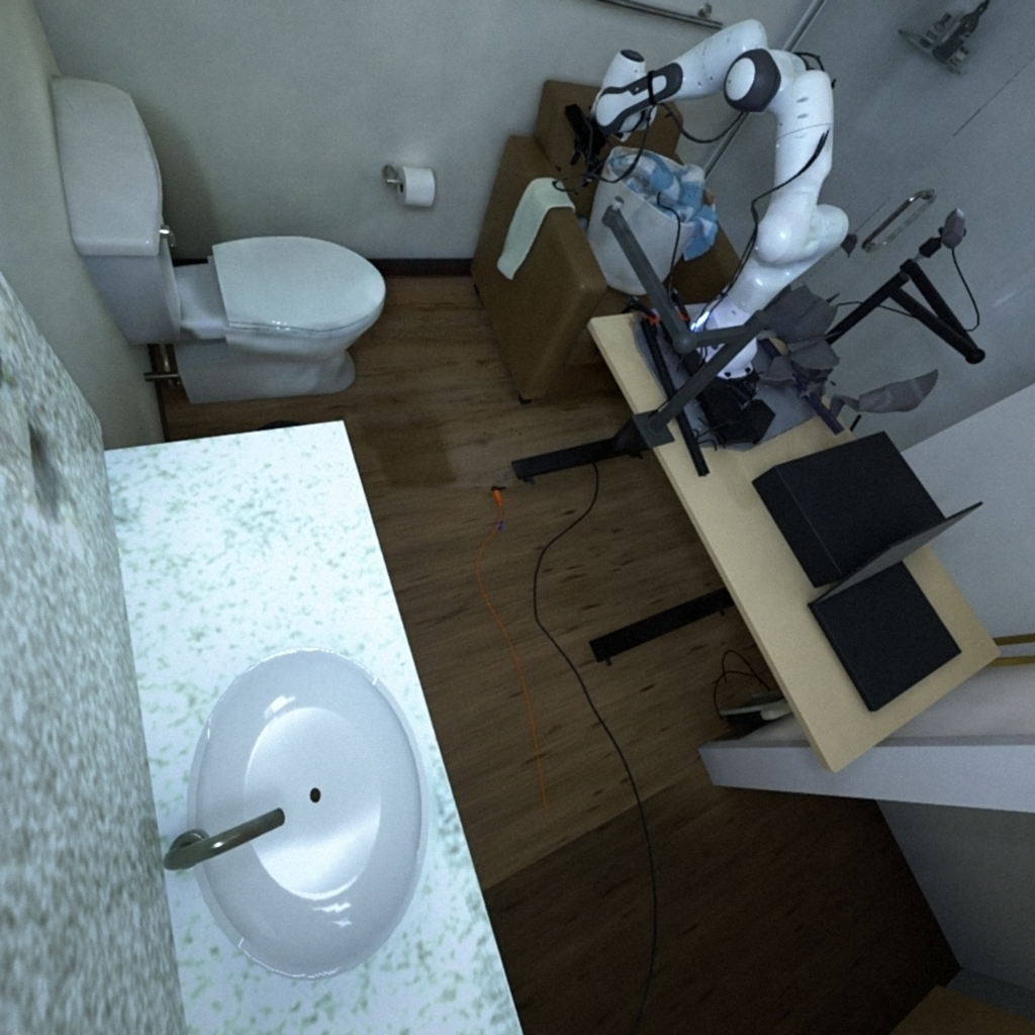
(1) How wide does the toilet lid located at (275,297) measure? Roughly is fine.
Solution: 0.5 meters
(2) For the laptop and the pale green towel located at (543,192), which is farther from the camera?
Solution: the pale green towel
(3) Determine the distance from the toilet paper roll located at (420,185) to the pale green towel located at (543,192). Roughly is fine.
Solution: 0.4 meters
